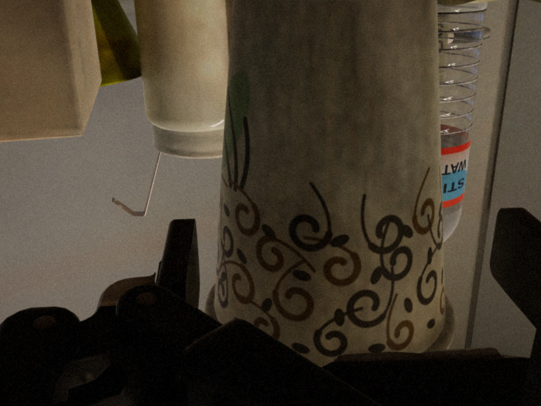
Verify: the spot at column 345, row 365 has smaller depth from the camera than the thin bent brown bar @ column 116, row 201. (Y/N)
Y.

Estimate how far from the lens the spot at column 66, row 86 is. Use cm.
In camera coordinates, the spot at column 66, row 86 has a depth of 22.4 cm.

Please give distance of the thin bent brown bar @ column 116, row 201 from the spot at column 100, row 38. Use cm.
distance from the thin bent brown bar @ column 116, row 201 to the spot at column 100, row 38 is roughly 34.0 cm

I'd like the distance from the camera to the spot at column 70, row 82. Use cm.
From the viewpoint of this photo, the spot at column 70, row 82 is 22.3 cm away.

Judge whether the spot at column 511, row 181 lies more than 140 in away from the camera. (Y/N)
N.

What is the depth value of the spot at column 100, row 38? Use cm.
In this image, the depth of the spot at column 100, row 38 is roughly 37.4 cm.

